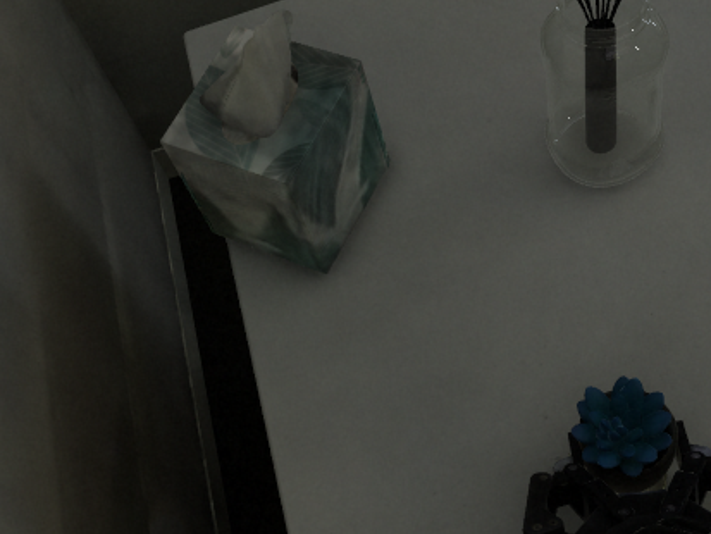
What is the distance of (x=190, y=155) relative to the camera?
83.9cm

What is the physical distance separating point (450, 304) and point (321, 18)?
319mm

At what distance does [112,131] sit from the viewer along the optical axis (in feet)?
5.179

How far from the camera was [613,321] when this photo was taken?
84.4 cm

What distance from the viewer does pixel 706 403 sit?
31.48 inches

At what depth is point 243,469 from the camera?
1.585 meters

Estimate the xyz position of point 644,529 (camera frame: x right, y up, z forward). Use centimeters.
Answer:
(14.8, -13.4, 58.8)

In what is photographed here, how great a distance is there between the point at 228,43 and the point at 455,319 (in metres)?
0.269

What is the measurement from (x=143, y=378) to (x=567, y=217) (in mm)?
636

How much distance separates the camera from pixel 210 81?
861 millimetres

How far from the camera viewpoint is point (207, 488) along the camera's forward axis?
149.9 centimetres

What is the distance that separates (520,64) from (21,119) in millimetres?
521

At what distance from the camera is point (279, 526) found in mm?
1534

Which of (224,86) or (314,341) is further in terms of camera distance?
(314,341)

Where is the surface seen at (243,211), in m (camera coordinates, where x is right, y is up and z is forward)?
(-0.085, 0.042, 0.880)

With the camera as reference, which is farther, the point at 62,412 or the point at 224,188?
the point at 62,412

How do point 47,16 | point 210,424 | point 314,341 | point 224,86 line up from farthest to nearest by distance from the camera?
point 210,424 → point 47,16 → point 314,341 → point 224,86
